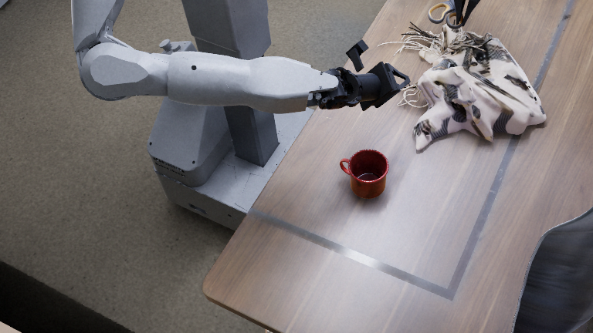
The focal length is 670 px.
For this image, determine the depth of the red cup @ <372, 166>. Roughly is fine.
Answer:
about 1.5 meters
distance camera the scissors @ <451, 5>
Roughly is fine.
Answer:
about 1.6 meters
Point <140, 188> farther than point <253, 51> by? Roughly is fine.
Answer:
about 0.7 meters
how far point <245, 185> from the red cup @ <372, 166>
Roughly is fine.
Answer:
about 0.9 meters
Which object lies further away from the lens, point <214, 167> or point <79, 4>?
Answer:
point <214, 167>
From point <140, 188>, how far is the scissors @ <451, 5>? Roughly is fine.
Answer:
about 1.5 meters
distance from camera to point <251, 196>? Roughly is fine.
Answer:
about 2.3 meters
